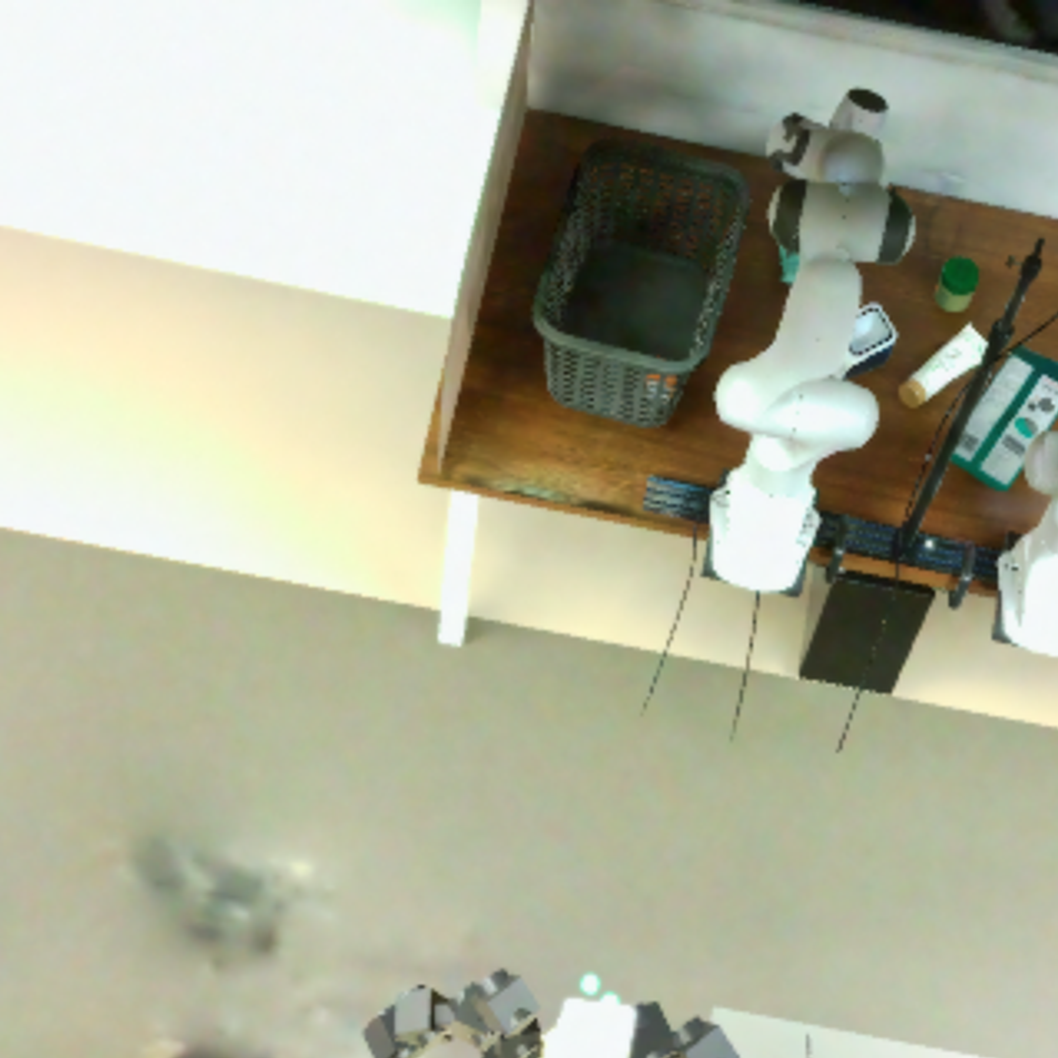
In three-dimensional space, how far apart are the grey plastic basket at [592, 363] and the white tube at [966, 356]? Reply in plain English. The distance is about 0.73 meters.
the depth at the grey plastic basket at [592, 363]? Reply in plain English. Somewhere near 4.25 meters.
Looking at the grey plastic basket at [592, 363], how wide is it? Reply in plain English. Maybe 0.30 meters.
Estimate the physical length of the grey plastic basket at [592, 363] from the picture. Reply in plain English. Roughly 0.47 meters.
Depth reading at the white tube? Reply in plain English. Approximately 4.56 meters.
